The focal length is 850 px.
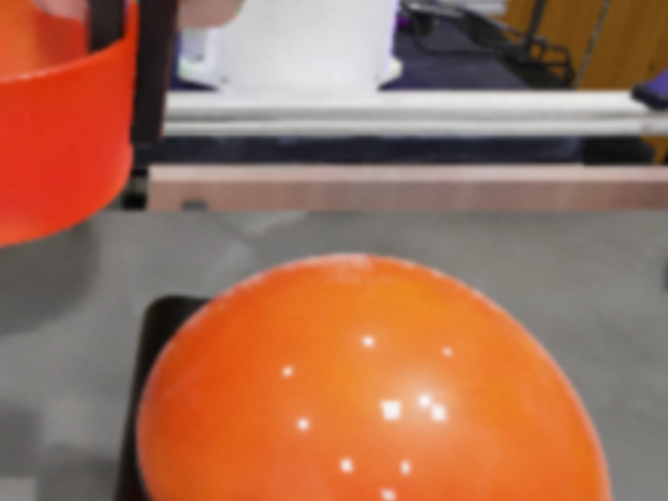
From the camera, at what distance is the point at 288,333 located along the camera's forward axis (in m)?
0.157

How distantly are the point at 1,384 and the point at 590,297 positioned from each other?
24.8cm

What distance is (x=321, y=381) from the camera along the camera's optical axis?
5.89 inches

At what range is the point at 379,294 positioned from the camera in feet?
0.535

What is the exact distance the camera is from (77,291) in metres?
0.338

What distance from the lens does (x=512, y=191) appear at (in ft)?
1.937

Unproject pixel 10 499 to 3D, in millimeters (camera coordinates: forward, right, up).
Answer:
(248, -98, -77)

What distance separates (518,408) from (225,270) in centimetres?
22.6

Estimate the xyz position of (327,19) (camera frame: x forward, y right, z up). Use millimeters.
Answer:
(641, -7, 171)

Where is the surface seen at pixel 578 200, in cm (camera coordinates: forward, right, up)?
(60.8, 14.7, 3.4)

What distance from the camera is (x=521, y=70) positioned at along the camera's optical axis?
2.891 ft

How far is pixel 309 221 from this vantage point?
0.415 m

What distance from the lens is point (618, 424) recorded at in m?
0.336

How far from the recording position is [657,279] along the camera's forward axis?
1.384ft
